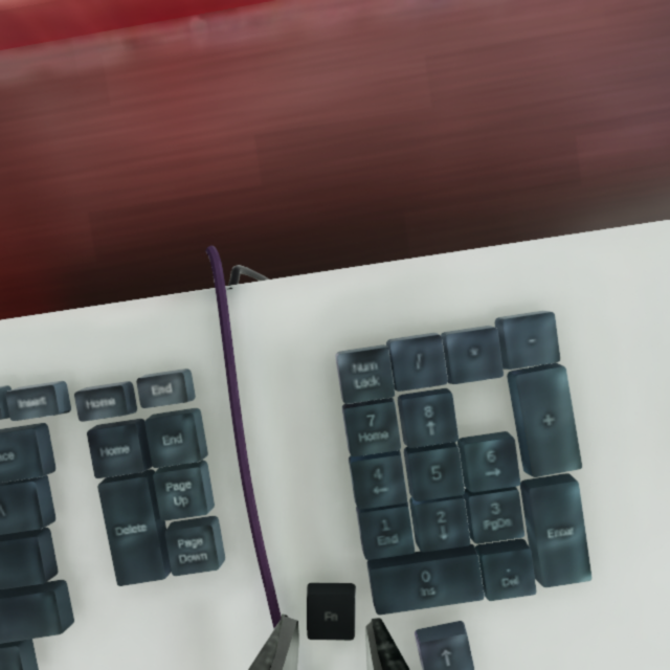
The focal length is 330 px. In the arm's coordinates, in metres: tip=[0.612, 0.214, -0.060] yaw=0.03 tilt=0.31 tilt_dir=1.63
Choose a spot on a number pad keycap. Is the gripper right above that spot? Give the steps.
Number pad keycap: at (433, 481)
Where the gripper would land: (329, 597)
Error right in the image ≈ 0.032 m
Error up in the image ≈ 0.036 m
Image right, in the arm's axes = (cos(yaw), sin(yaw)) = (cos(0.03), sin(0.03)) = (1.000, 0.030)
Image up, in the arm's axes = (-sin(yaw), cos(yaw)) = (-0.030, 1.000)
Move = error right × image right + error up × image up = 0.032 × (1.000, 0.030) + 0.036 × (-0.030, 1.000) = (0.031, 0.037) m
Goal = tip + move = (0.612, 0.214) + (0.031, 0.037) = (0.643, 0.251) m
Length of the move = √(0.031² + 0.037²) = 0.048 m
Lined up (within 0.02 m)? 0.048 ≥ 0.02, so no
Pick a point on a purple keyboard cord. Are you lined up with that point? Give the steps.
Purple keyboard cord: at (231, 379)
Where the gripper would land: (329, 597)
Error right in the image ≈ -0.030 m
Error up in the image ≈ 0.067 m
Image right, in the arm's axes = (cos(yaw), sin(yaw)) = (cos(0.03), sin(0.03)) = (1.000, 0.030)
Image up, in the arm's axes = (-sin(yaw), cos(yaw)) = (-0.030, 1.000)
Move = error right × image right + error up × image up = -0.030 × (1.000, 0.030) + 0.067 × (-0.030, 1.000) = (-0.032, 0.066) m
Goal = tip + move = (0.612, 0.214) + (-0.032, 0.066) = (0.580, 0.280) m
Length of the move = √((-0.032)² + 0.066²) = 0.073 m
Lined up (within 0.02 m)? 0.073 ≥ 0.02, so no
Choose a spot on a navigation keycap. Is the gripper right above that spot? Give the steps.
Navigation keycap: at (182, 496)
Where the gripper would land: (329, 597)
Error right in the image ≈ -0.045 m
Error up in the image ≈ 0.031 m
Image right, in the arm's axes = (cos(yaw), sin(yaw)) = (cos(0.03), sin(0.03)) = (1.000, 0.030)
Image up, in the arm's axes = (-sin(yaw), cos(yaw)) = (-0.030, 1.000)
Move = error right × image right + error up × image up = -0.045 × (1.000, 0.030) + 0.031 × (-0.030, 1.000) = (-0.046, 0.030) m
Goal = tip + move = (0.612, 0.214) + (-0.046, 0.030) = (0.566, 0.244) m
Length of the move = √((-0.046)² + 0.030²) = 0.055 m
Lined up (within 0.02 m)? 0.055 ≥ 0.02, so no
